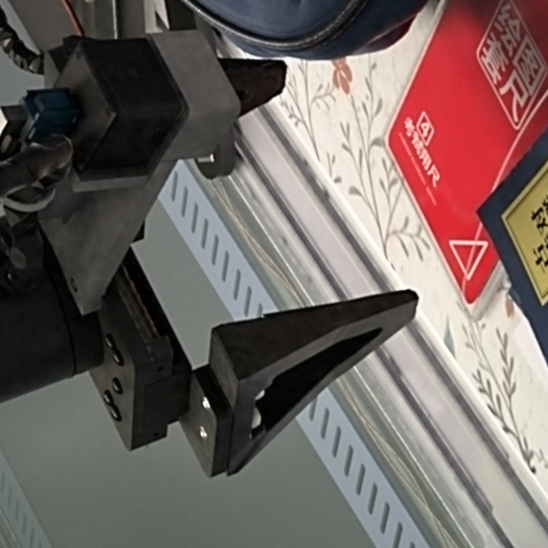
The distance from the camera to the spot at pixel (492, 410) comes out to 104 cm.
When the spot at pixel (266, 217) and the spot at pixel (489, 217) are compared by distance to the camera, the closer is the spot at pixel (489, 217).
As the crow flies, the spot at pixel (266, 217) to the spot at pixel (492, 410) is 19 cm.
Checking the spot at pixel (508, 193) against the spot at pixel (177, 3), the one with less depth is the spot at pixel (508, 193).
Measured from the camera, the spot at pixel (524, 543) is 105 cm away.
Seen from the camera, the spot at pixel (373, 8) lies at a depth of 95 cm.
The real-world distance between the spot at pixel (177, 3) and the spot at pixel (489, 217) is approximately 32 cm.
